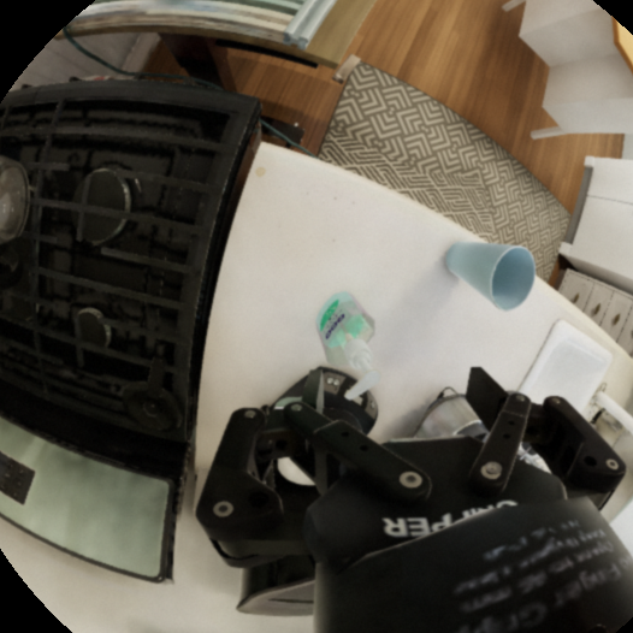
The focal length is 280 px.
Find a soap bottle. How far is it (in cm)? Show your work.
Pixel: (350, 320)
Edge pixels: (323, 347), (362, 308)
Apparent size = √((362 − 323)² + (347 − 308)²) = 55 px
True size ≈ 6.6 cm
Distance = focal length × true size / apparent size = 280 × 6.6 / 55 = 33.6 cm
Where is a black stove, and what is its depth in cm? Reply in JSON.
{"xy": [190, 294], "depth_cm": 32.2}
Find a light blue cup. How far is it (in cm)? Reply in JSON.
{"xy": [509, 274], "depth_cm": 36.4}
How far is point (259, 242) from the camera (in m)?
0.349
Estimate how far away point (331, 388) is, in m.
0.427
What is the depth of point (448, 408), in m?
0.459
